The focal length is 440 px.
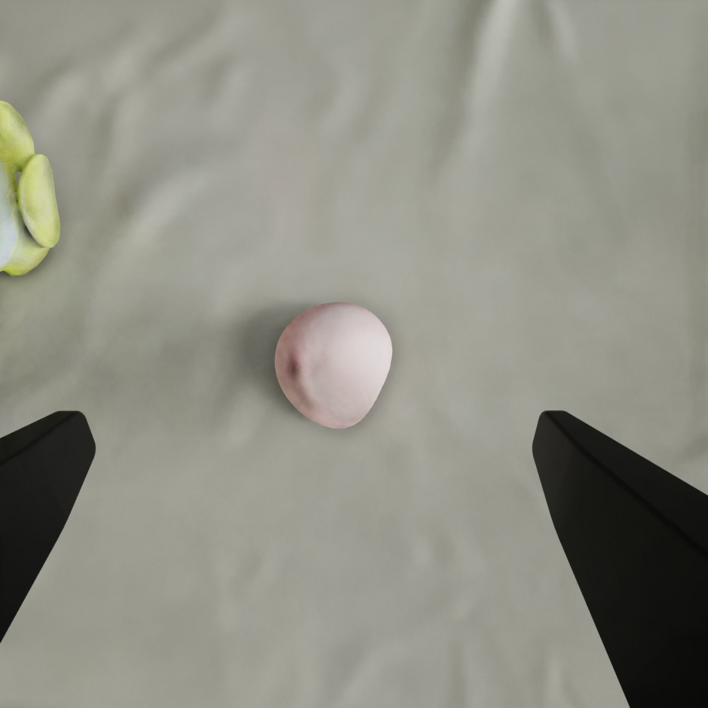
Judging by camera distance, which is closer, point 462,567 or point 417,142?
point 462,567

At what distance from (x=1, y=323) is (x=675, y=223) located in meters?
0.437

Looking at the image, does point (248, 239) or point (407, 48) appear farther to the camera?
point (407, 48)

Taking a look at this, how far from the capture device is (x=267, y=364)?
0.270 metres

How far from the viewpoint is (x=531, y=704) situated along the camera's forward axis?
0.237m

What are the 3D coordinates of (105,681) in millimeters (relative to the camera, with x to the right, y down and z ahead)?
(-135, 178, 239)

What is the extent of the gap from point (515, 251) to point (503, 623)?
0.724ft

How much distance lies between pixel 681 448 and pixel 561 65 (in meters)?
0.268

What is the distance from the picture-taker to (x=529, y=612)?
24.6 centimetres

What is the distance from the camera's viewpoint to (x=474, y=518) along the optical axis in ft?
0.836

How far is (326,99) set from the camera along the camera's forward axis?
304 millimetres

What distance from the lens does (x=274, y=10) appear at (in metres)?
0.319

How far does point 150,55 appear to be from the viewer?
311 millimetres

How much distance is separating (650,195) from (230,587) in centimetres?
36.0

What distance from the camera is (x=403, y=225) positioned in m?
0.288

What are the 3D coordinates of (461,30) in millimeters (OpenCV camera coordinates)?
(77, -231, 314)

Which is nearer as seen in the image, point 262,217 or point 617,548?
point 617,548
